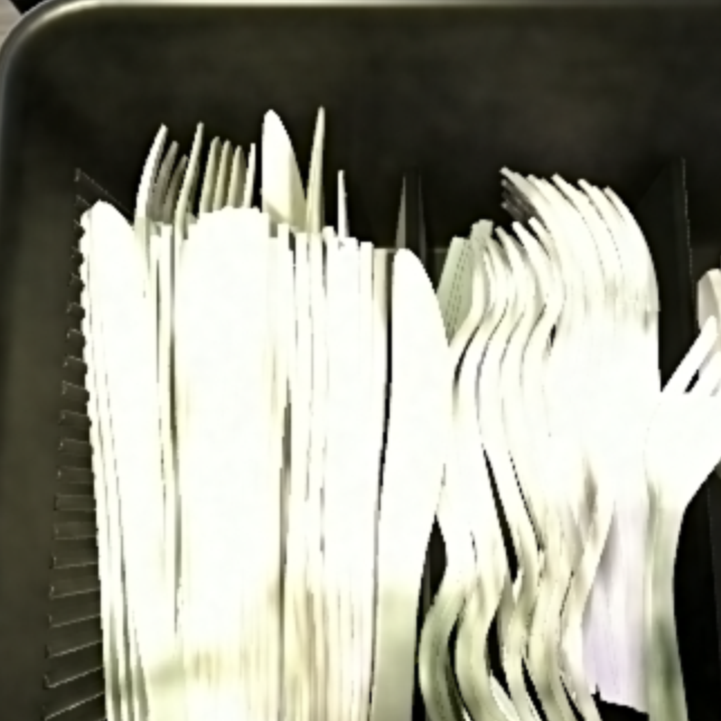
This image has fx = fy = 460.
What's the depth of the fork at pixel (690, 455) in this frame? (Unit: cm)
11.1
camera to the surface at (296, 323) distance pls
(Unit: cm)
13.4
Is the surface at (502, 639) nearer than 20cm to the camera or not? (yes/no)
yes
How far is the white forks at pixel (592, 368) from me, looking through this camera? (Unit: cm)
12.5
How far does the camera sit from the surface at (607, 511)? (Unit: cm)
10.9
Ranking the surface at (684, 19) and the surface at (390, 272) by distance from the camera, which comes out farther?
surface at (390, 272)
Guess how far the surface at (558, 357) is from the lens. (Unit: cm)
12.6
